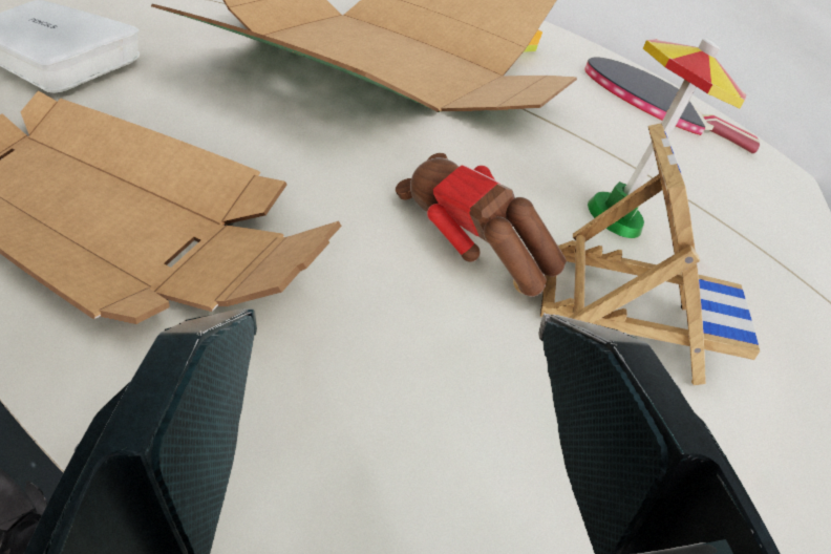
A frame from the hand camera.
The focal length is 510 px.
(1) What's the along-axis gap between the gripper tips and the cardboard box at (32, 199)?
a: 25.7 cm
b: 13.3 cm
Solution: b
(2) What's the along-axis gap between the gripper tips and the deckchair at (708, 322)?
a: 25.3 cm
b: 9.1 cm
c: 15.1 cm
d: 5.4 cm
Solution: b
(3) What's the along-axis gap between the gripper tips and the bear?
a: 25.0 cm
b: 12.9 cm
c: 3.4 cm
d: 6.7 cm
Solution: b
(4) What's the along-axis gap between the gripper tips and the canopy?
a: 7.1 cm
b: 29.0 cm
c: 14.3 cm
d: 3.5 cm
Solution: c
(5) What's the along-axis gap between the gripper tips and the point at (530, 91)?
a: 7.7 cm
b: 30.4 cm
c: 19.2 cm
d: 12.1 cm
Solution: b
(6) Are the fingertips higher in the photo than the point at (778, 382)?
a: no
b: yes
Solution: b
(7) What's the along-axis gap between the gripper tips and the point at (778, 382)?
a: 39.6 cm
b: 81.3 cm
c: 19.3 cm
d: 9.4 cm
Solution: d
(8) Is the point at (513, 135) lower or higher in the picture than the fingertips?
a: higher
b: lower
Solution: a
